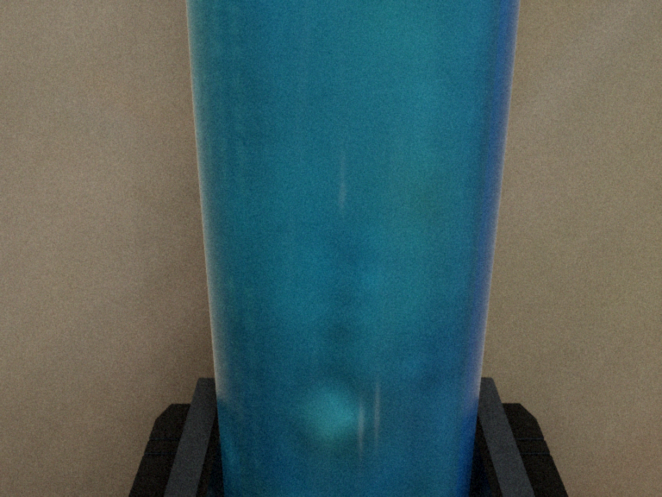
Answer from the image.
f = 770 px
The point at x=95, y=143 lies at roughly 0.184 m from the camera.
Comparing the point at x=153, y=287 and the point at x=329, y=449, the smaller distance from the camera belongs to the point at x=329, y=449.
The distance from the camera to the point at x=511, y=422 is 0.143 m.
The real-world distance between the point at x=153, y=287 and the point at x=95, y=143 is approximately 0.040 m.
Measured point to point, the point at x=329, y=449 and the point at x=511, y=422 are 0.045 m apart.
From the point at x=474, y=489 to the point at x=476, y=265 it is 0.047 m.
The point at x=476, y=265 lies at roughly 0.110 m from the camera.
